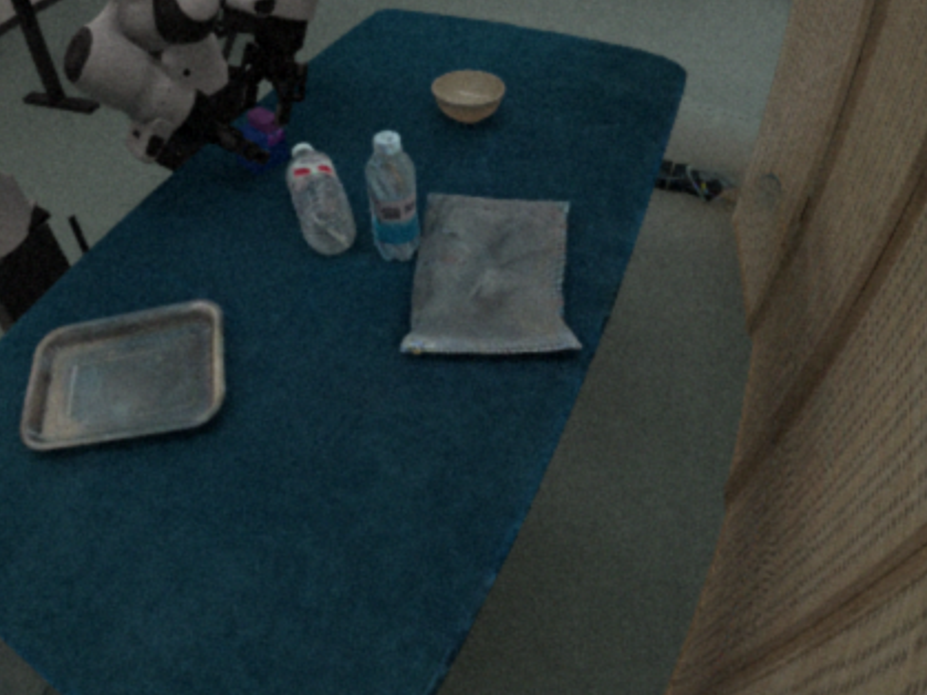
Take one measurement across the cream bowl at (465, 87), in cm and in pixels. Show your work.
True span ≈ 11.2 cm
Opposite edges: (434, 96), (501, 96)
Apparent span = 501 - 434 = 67 px
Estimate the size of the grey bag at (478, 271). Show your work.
True span ≈ 17.9 cm
Opposite edges: (416, 273), (563, 270)
Apparent span = sqrt((563 - 416)^2 + (273 - 270)^2) = 147 px
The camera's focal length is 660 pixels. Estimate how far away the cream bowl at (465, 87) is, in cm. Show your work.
Depth = focal length * true span / apparent span = 660 * 11.2 / 67 = 110.3 cm
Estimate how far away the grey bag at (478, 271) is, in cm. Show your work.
Depth = focal length * true span / apparent span = 660 * 17.9 / 147 = 80.4 cm
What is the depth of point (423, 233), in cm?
83.4
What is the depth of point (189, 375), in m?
0.73
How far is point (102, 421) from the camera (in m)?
0.69
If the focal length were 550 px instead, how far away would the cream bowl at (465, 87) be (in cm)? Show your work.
Depth = focal length * true span / apparent span = 550 * 11.2 / 67 = 91.9 cm
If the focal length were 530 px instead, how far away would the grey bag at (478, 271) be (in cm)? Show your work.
Depth = focal length * true span / apparent span = 530 * 17.9 / 147 = 64.5 cm
